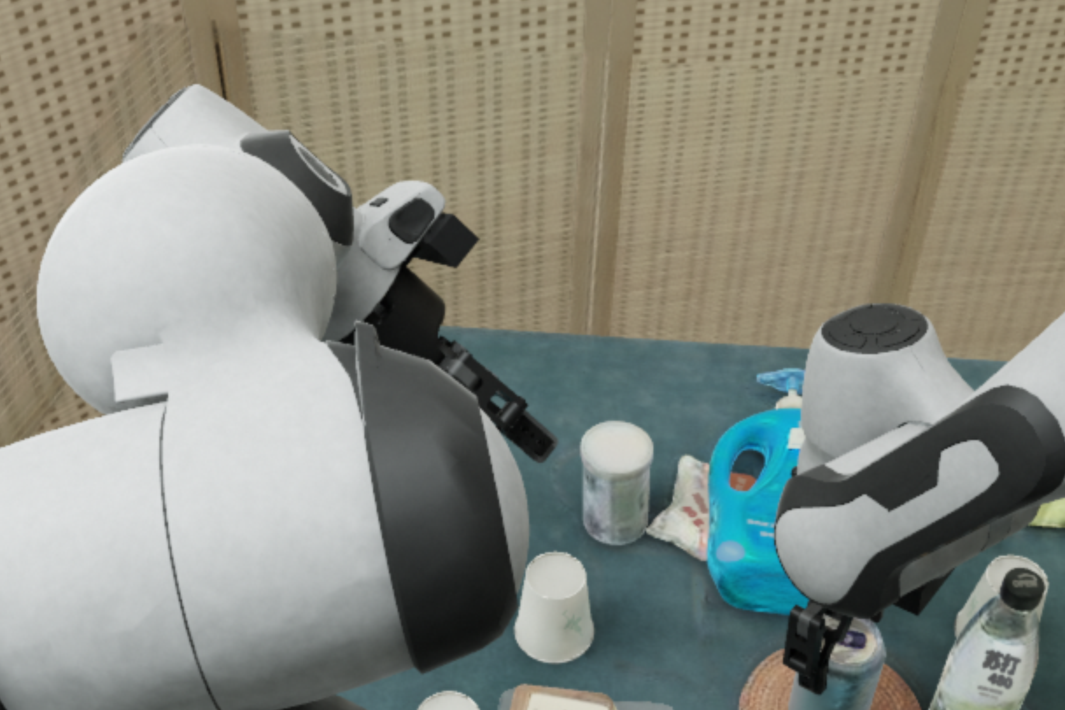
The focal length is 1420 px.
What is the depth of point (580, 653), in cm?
127.0
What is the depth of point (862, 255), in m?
2.18
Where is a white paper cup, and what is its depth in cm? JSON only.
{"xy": [559, 628], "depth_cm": 123.7}
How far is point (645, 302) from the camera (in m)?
2.19
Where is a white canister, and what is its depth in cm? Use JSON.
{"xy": [624, 516], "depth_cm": 133.7}
